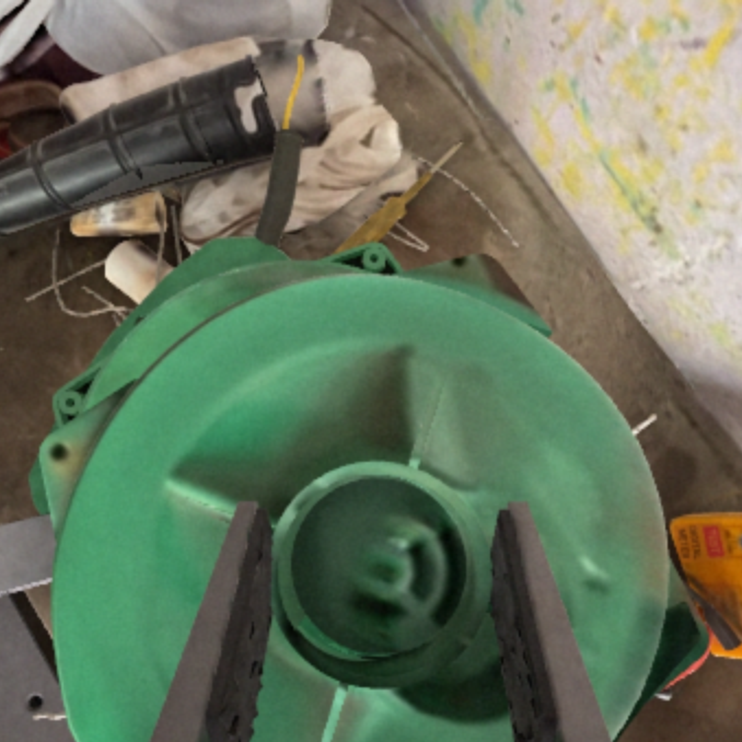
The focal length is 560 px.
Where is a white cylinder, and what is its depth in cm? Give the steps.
Position in the image: (141, 268)
Opposite edges: (118, 288), (149, 249)
Span in the image = √((149 − 118)² + (288 − 249)²) = 50 px
Real span ≈ 2.7 cm
Distance = focal length × real span / span in the image = 560 × 2.7 / 50 = 30.2 cm
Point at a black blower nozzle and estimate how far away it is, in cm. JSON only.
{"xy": [160, 141], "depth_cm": 26.2}
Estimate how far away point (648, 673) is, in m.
0.144
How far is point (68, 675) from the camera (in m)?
0.135
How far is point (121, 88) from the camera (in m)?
0.300
